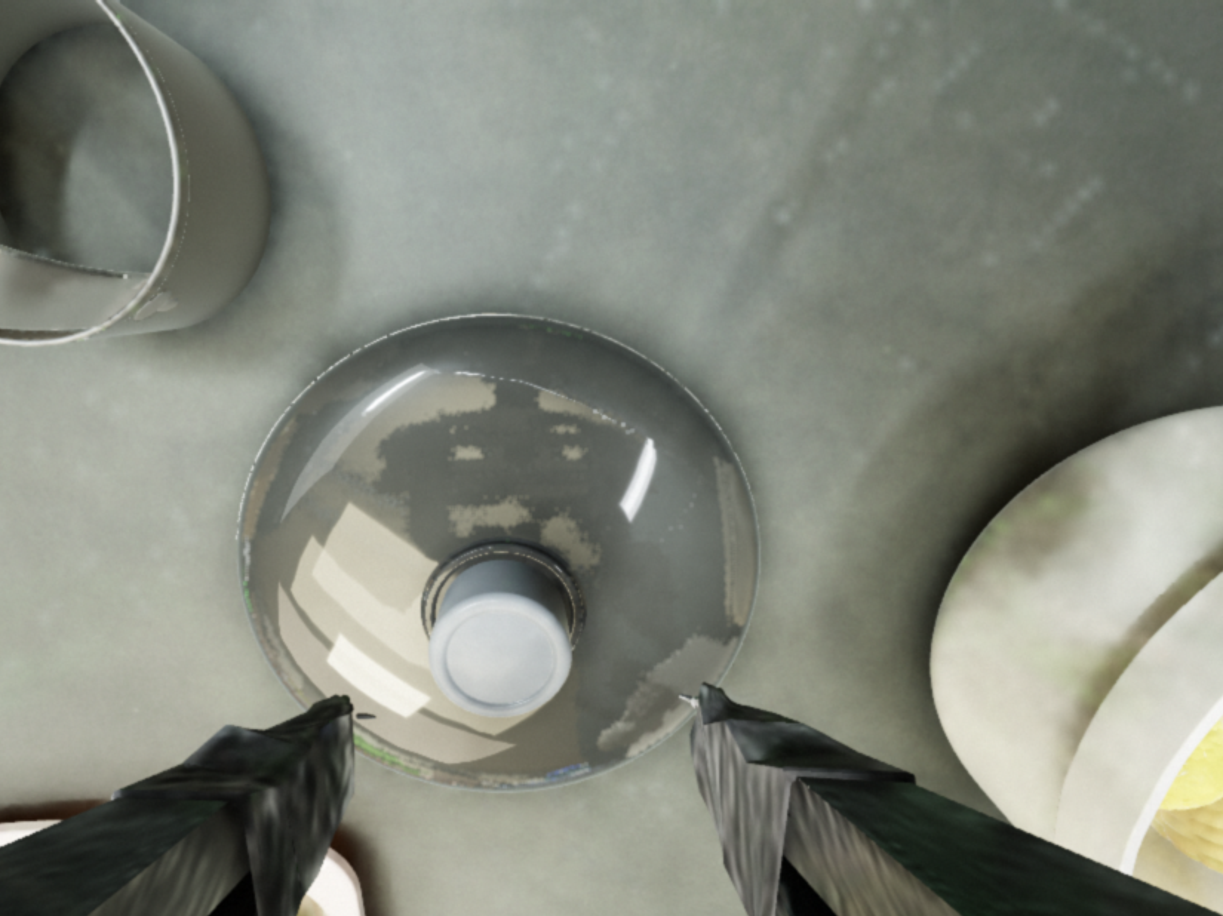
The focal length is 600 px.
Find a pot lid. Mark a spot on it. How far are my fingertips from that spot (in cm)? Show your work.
Where the fingertips would meet: pixel (528, 711), depth ≈ 8.9 cm
Pot lid: pixel (506, 605), depth ≈ 10.4 cm
Ahead = object depth − fingertip depth = 10.4 − 8.9 = 1.5 cm
Right of the fingertips ≈ -0.4 cm
Down from the fingertips ≈ -1.3 cm
Distance = √(ahead² + right² + down²) = √(1.5² + (-0.4)² + (-1.3)²) = 2.0 cm
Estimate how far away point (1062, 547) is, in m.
0.109
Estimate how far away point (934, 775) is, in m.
0.156
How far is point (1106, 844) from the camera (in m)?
0.088
